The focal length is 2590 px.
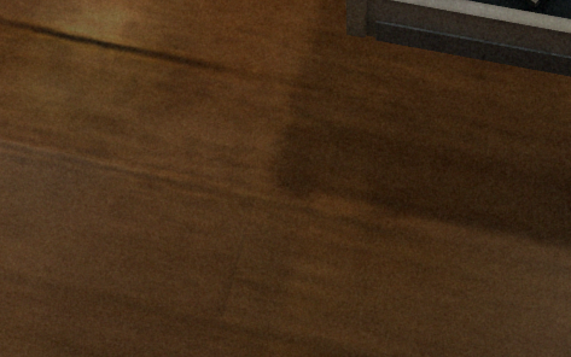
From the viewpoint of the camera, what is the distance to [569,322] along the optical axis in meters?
2.566

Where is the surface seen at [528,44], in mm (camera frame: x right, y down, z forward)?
(195, -109, 2101)

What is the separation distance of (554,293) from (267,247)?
11.36 inches

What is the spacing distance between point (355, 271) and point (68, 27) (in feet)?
1.347

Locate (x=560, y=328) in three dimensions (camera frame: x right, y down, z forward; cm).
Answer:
(27.0, 14.7, 256.4)

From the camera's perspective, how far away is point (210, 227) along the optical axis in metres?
2.617

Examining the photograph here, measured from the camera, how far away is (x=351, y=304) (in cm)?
257.9

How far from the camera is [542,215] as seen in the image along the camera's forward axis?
261.6 cm

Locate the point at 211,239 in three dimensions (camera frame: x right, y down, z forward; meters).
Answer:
(-0.074, 0.061, 2.612)

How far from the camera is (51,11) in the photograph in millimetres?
2728

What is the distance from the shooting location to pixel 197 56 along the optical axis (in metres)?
2.701

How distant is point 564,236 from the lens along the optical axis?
2606 mm

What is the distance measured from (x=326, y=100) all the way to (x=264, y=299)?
23.0 cm

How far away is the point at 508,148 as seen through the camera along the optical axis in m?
2.648

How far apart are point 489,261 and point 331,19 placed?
31.6 centimetres

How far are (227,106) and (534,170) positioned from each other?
1.050ft

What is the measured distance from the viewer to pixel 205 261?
8.536 feet
